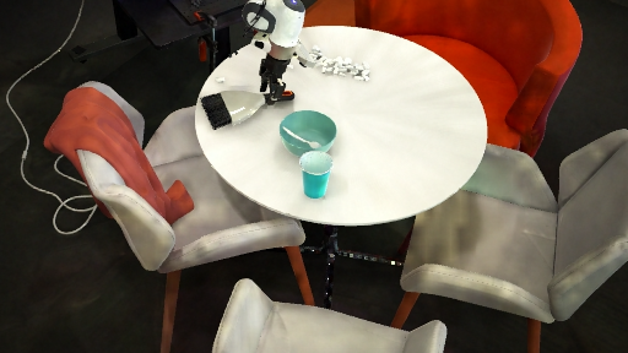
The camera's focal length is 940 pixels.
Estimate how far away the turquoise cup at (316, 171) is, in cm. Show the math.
Actual size: about 13.5 cm
Endpoints: (316, 151), (316, 198)
Apparent size = 198 - 151 = 47 px
Distance from the camera = focal length * actual size / apparent size = 940 * 13.5 / 47 = 270.0 cm
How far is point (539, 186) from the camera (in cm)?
308.5
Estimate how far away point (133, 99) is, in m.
4.068
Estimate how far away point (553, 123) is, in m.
4.085
